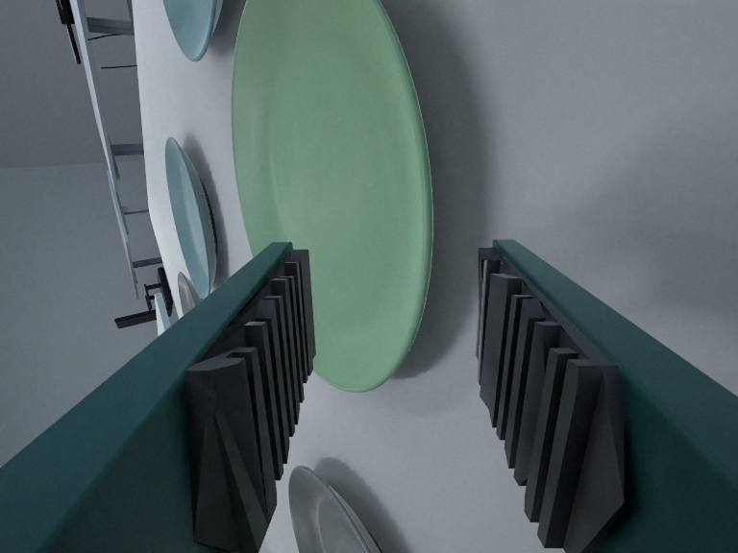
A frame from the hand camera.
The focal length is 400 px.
Q: Range to point column 369, row 217 in mm? Leave out the unit.
A: 160
Q: From the gripper's perspective, how far above or below its aim is point column 200, row 45 in mm? Leave out the unit. Use signs: + is down.
A: -85
Q: quick check: point column 200, row 45 left or right of the tool tip
A: left
Q: On the wrist camera, does the arm need to shift up or down to be pointed dead at point column 416, row 189?
A: up
Q: How much further along its pointing direction must the tool tip go to reach the level of point column 200, row 45 in mm? Leave out the unit.
A: 234
